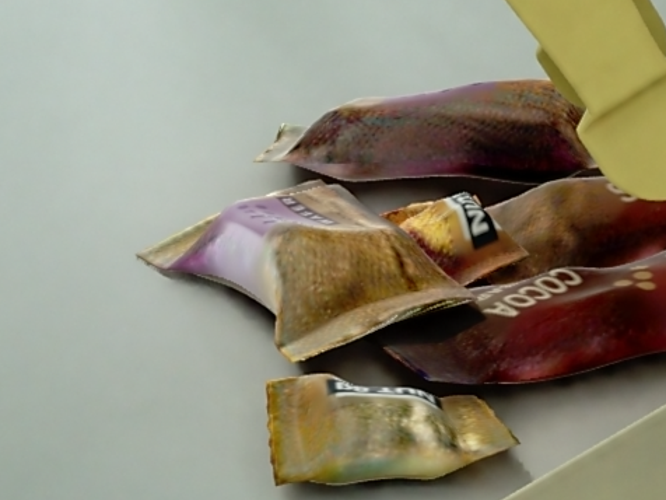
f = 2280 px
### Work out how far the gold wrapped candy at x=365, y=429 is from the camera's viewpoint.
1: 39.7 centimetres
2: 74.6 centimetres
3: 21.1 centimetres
1

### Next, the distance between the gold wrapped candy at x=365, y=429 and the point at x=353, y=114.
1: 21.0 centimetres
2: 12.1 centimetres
2

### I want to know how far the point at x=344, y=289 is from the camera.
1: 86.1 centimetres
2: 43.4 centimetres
2

